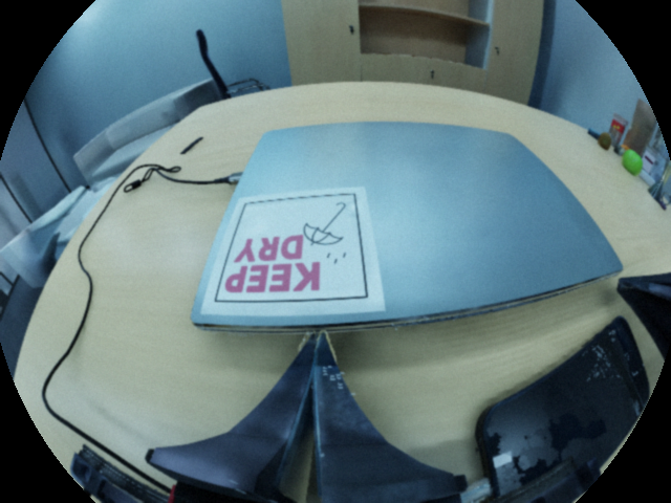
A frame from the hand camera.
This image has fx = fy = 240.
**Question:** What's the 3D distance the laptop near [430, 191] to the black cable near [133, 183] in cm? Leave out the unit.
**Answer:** 36.2

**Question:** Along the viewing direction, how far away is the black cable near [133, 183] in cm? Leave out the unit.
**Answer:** 24.1

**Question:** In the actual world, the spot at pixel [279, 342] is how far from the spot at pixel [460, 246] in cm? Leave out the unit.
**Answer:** 11.0

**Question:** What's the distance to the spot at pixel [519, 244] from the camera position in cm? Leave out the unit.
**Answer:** 11.9

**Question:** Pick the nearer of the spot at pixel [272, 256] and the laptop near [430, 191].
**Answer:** spot at pixel [272, 256]

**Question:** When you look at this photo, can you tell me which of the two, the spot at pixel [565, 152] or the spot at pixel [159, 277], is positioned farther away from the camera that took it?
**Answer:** spot at pixel [565, 152]

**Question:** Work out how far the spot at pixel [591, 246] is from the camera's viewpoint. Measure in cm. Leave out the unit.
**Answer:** 11.1

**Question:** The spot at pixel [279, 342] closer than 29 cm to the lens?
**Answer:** Yes

